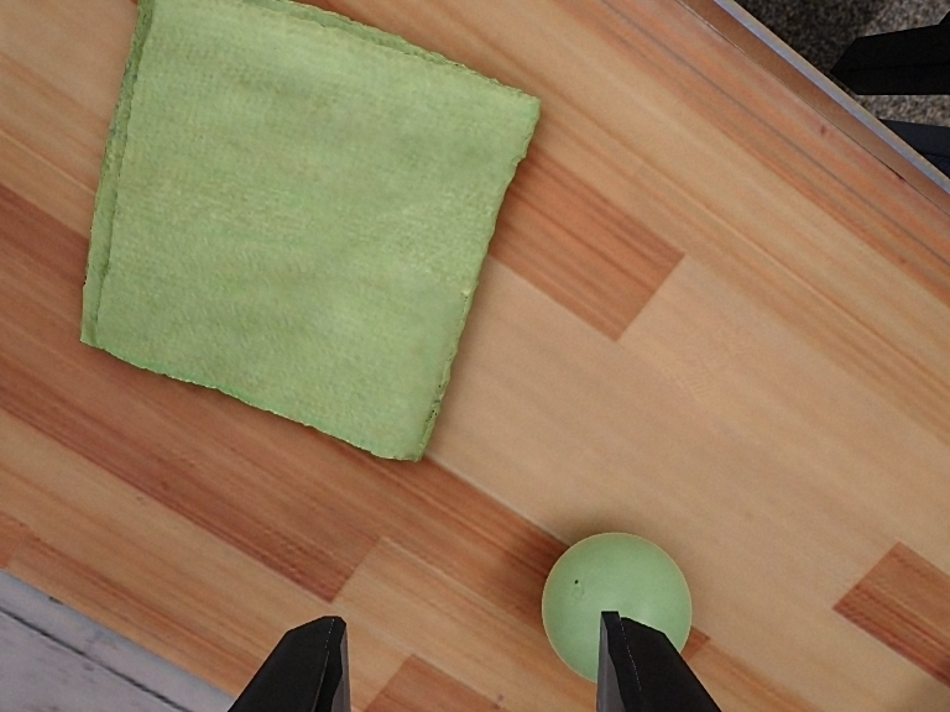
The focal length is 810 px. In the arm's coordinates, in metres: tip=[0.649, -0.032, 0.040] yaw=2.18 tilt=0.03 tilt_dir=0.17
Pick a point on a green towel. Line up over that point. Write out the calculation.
Green towel: pixel (328, 155)
Spot straight below the gripper: (478, 490)
Gap right in the image ≈ -0.038 m
Gap up in the image ≈ 0.097 m
Image right, in the arm's axes = (cos(yaw), sin(yaw)) = (cos(2.18), sin(2.18)) = (-0.572, 0.820)
Image up, in the arm's axes = (-sin(yaw), cos(yaw)) = (-0.820, -0.572)
Move = gap right * image right + gap up * image up = -0.038 * (-0.572, 0.820) + 0.097 * (-0.820, -0.572) = (-0.058, -0.087) m
Goal = tip + move = (0.649, -0.032) + (-0.058, -0.087) = (0.591, -0.119) m
Length of the move = sqrt((-0.058)^2 + (-0.087)^2) = 0.105 m
Already lined up (within 0.02 m)? 0.105 >= 0.02, so no
